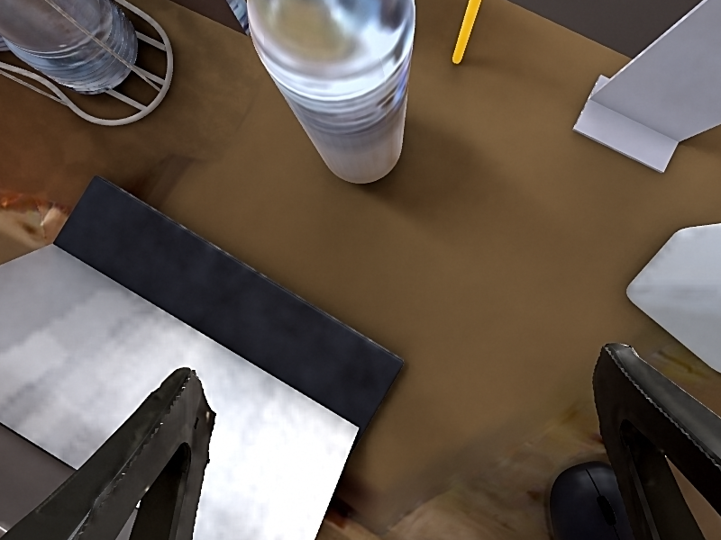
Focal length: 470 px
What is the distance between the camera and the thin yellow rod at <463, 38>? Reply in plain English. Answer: About 27.2 cm from the camera.
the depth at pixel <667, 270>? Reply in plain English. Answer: That's 26.3 cm.
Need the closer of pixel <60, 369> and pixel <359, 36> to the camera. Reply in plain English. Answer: Pixel <359, 36> is closer.
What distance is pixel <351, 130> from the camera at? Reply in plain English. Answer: Close to 18.6 cm.
